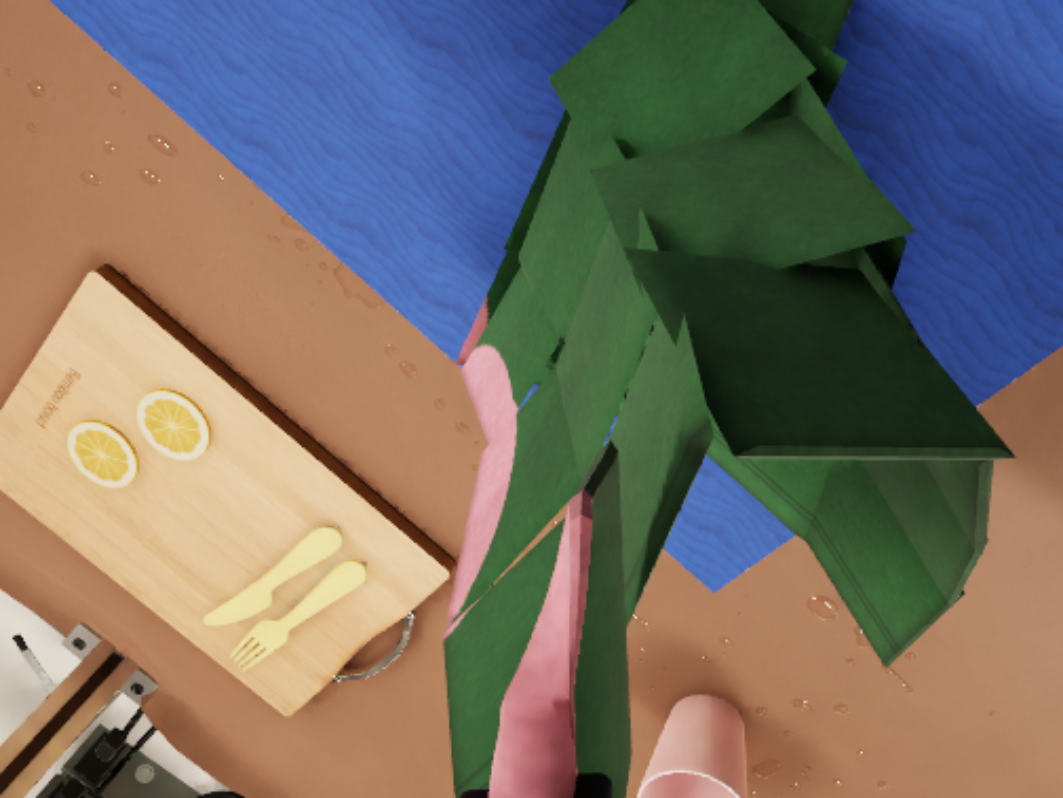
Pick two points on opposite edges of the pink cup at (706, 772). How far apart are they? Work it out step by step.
Actual size ≈ 7.1 cm
Edges: (645, 772), (746, 772)
Size in pixels = 746 - 645 = 101 px
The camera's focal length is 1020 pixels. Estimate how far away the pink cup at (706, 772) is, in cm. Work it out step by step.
Distance = focal length × actual size / size in pixels = 1020 × 7.1 / 101 = 71.7 cm
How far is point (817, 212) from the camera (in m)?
0.311
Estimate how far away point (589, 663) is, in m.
0.182
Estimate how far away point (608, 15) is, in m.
0.458
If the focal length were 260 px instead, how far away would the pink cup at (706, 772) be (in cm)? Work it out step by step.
Distance = focal length × actual size / size in pixels = 260 × 7.1 / 101 = 18.3 cm
